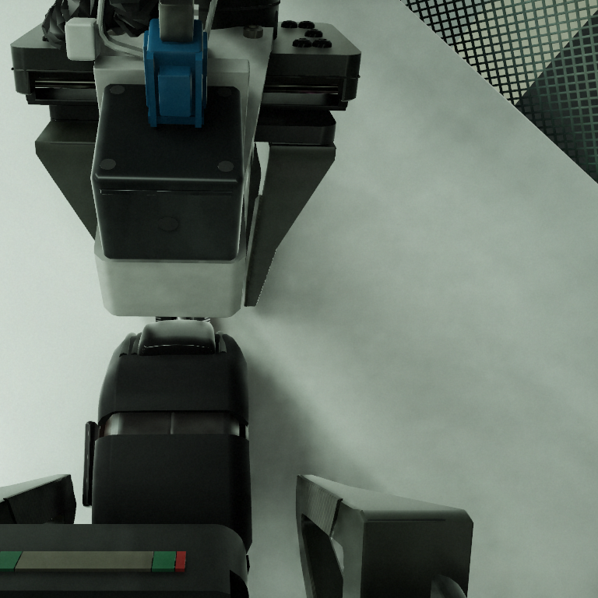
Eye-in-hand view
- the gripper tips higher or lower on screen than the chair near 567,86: lower
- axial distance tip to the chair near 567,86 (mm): 158
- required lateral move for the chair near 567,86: right
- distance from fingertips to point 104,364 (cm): 8
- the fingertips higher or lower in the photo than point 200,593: higher
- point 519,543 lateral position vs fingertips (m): right by 0.12
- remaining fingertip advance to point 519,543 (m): 0.04
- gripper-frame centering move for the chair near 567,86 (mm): right by 180, up by 132
